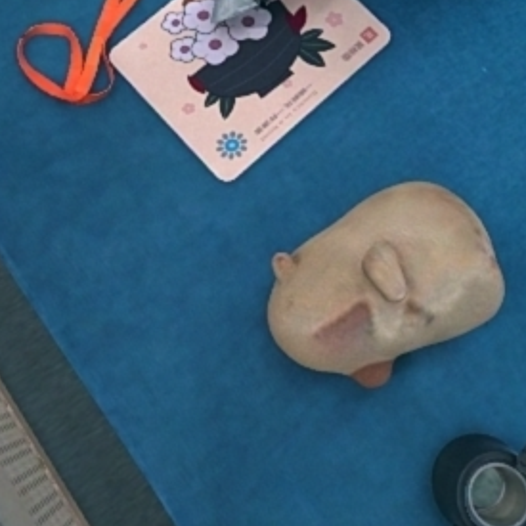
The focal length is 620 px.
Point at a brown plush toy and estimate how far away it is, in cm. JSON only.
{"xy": [343, 299], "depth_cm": 54.3}
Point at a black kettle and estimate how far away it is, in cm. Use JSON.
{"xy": [467, 456], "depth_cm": 57.1}
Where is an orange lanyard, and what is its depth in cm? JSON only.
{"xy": [83, 85], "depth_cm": 69.4}
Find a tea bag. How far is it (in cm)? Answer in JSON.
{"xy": [230, 0], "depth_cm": 67.3}
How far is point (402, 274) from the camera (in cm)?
52.7
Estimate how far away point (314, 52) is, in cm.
71.3
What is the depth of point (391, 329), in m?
0.54
